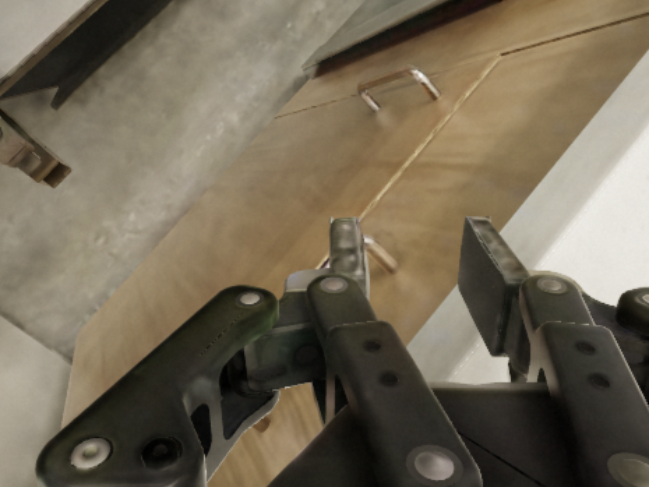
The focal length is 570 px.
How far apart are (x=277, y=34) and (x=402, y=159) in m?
0.72

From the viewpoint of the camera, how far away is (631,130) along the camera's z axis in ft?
0.65

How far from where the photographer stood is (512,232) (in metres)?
0.21

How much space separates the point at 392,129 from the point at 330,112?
21.4 centimetres

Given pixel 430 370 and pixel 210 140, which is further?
pixel 210 140

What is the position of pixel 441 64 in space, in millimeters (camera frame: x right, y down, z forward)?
(96, -148, 474)

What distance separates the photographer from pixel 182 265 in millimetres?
647

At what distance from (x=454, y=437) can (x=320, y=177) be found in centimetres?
42.5

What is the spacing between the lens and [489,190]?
0.28 m

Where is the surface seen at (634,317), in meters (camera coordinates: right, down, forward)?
(0.063, 0.015, 0.120)

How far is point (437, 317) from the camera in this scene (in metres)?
0.20

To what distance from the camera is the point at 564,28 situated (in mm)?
351

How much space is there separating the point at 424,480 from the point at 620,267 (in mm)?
153

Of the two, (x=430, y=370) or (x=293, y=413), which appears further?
(x=293, y=413)

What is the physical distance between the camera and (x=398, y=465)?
0.07m

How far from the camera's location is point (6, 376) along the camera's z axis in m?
0.73

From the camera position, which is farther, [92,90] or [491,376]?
[92,90]
